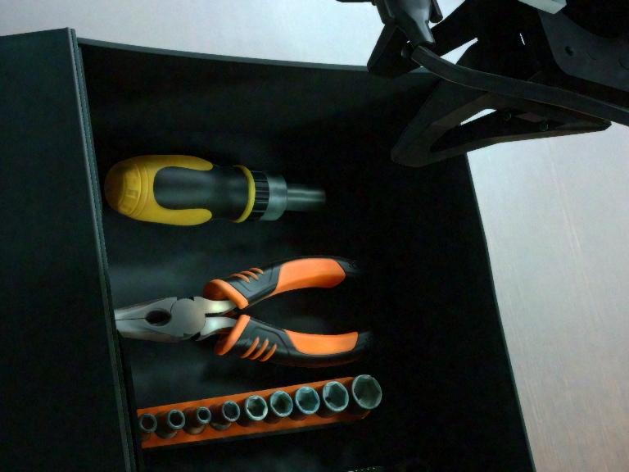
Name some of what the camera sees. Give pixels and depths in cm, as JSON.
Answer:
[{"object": "steel socket", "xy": [329, 406], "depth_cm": 66.5}]

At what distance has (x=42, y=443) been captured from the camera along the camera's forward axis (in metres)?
0.549

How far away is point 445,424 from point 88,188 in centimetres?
20.8

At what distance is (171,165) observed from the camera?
0.658 metres

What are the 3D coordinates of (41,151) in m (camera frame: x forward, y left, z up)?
(0.581, 0.102, 0.032)

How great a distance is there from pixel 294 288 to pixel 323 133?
8.5 cm

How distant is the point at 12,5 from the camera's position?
0.686 metres

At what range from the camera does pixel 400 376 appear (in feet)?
2.357

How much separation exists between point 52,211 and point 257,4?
221 millimetres

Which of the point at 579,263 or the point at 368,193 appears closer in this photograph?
the point at 368,193

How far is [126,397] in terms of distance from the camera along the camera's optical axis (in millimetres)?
564

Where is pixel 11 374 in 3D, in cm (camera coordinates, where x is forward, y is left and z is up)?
(55.5, 10.8, -5.0)

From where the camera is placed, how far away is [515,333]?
0.769 meters

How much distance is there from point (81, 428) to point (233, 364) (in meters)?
0.134

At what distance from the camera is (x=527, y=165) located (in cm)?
81.2

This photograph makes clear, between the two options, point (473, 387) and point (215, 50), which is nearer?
point (473, 387)

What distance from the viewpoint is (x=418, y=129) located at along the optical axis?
587 mm

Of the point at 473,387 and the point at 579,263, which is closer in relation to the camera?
the point at 473,387
